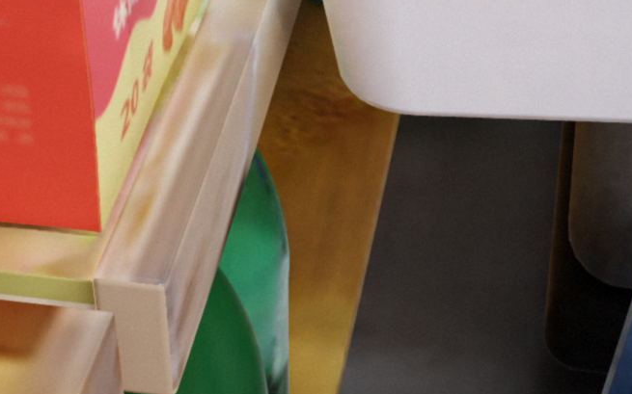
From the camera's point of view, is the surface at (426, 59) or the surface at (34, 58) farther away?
surface at (426, 59)

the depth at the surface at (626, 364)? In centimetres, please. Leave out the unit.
83.9

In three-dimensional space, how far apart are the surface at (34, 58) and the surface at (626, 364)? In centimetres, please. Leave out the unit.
53.1

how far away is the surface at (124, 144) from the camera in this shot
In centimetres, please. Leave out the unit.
44.4

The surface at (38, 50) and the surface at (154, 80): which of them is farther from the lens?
surface at (154, 80)

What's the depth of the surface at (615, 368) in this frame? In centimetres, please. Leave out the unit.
85.0

